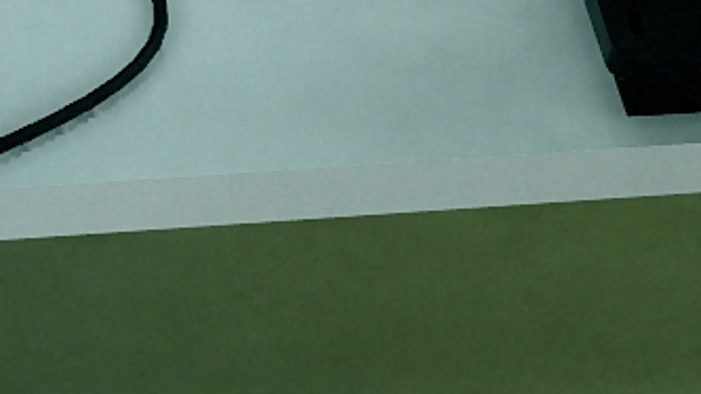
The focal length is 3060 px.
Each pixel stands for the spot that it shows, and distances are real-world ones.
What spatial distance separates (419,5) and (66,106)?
0.126m

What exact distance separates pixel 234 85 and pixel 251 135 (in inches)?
0.82

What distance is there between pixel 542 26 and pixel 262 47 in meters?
0.092

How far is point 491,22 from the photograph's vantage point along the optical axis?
98.3 centimetres

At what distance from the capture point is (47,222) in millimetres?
928

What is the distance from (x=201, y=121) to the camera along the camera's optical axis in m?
0.939

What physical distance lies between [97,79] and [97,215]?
0.144ft

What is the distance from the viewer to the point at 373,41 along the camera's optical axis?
38.19 inches

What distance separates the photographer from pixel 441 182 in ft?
3.121

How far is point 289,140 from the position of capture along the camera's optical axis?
939mm

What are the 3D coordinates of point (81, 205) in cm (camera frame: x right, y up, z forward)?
(-8.1, -0.3, 92.5)

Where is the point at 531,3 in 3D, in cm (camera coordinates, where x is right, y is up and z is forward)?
(5.9, 6.3, 99.1)

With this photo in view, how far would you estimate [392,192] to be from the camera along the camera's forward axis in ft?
3.119

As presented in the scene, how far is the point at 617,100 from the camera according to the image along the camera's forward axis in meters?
0.969

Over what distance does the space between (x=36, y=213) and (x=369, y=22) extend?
12.8 centimetres

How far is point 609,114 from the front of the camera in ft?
3.163

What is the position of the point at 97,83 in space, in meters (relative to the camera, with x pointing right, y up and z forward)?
(-0.077, 0.035, 0.943)

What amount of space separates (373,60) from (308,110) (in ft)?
0.103
